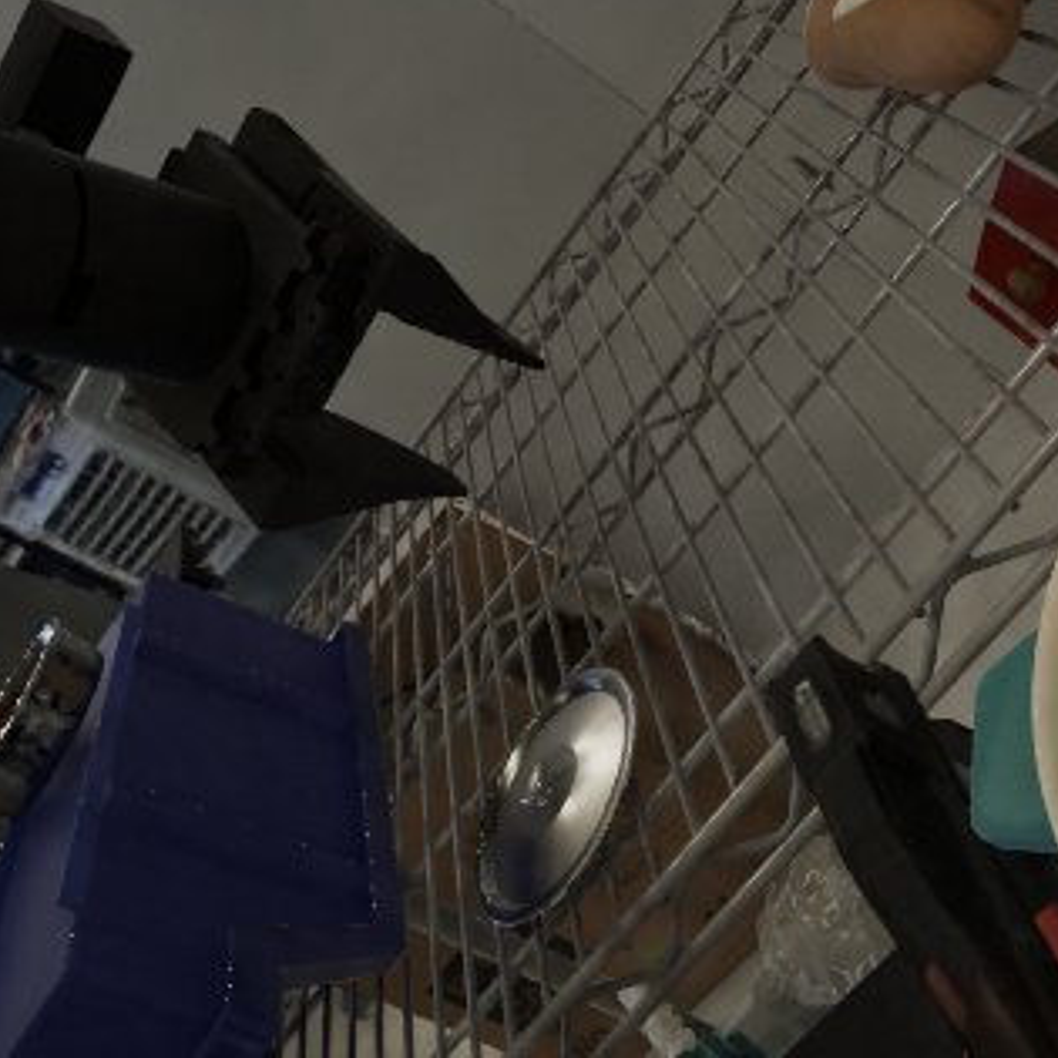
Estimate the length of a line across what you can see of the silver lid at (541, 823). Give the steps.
Physical size ≈ 9.7 cm
Opposite edges: (493, 920), (617, 672)
Size in the image = sqrt((617 - 493)^2 + (920 - 672)^2) = 277 px
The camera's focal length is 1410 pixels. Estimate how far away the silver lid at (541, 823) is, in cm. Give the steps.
Distance = focal length * physical size / size in the image = 1410 * 9.7 / 277 = 49.4 cm
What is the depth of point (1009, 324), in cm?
81.4
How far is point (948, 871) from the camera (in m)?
0.24
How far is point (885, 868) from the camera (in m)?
0.23
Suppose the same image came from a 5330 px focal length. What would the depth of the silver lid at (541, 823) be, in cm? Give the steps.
Distance = focal length * physical size / size in the image = 5330 * 9.7 / 277 = 186.6 cm
